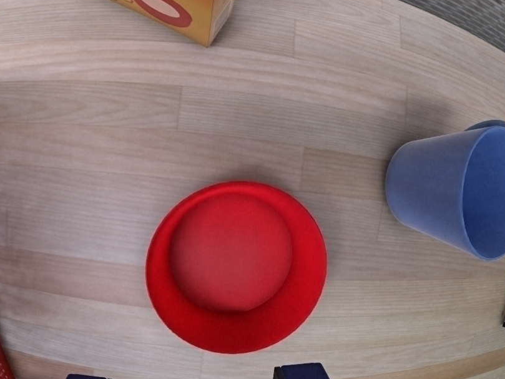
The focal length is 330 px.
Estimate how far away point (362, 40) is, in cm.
23.8
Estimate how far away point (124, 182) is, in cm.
24.5
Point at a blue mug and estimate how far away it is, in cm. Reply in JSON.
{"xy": [436, 193], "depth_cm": 17.5}
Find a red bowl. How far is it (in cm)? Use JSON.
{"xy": [210, 295], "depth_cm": 25.4}
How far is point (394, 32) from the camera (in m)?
0.237
